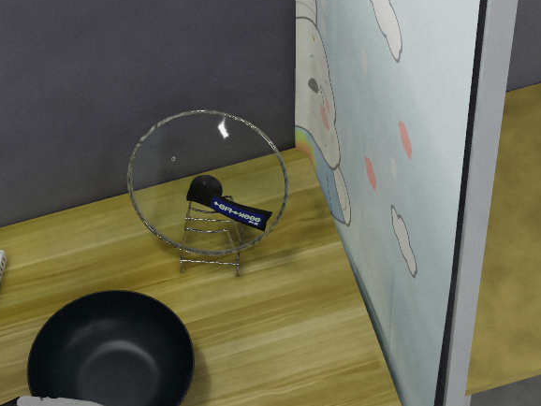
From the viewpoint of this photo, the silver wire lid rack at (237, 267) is 316 centimetres away.
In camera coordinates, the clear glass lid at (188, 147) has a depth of 304 centimetres.
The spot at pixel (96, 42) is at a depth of 288 centimetres.
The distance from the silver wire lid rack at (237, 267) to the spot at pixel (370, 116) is 57 centimetres.
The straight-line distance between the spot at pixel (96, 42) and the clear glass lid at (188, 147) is 29 centimetres.
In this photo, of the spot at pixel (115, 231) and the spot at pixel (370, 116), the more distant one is the spot at pixel (115, 231).
